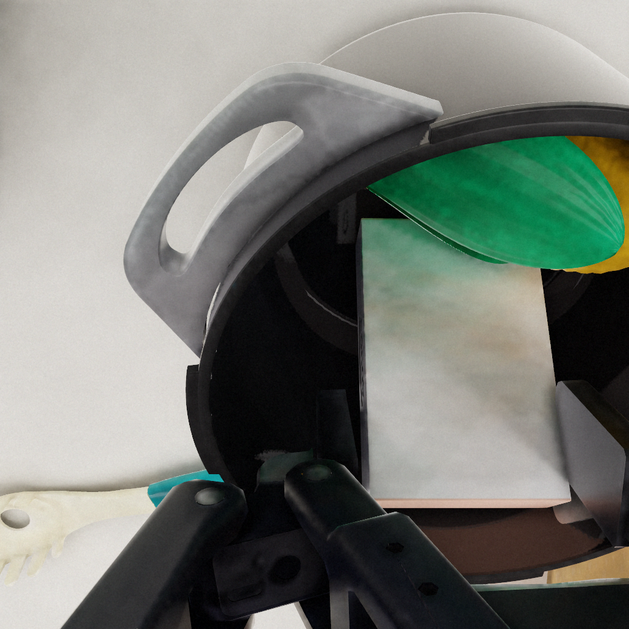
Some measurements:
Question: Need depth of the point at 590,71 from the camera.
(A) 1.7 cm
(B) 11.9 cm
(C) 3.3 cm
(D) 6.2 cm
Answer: (B)

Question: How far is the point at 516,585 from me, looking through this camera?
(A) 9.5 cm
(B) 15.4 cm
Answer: (A)

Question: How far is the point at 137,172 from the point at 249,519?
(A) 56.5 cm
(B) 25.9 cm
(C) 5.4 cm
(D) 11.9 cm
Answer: (D)

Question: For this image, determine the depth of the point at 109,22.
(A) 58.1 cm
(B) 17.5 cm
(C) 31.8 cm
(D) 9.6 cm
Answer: (B)

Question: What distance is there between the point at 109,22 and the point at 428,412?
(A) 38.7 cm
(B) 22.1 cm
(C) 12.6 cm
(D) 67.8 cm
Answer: (C)

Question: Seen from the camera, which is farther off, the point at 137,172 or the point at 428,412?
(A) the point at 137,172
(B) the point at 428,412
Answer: (A)

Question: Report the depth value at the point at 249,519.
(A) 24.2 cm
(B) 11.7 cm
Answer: (B)

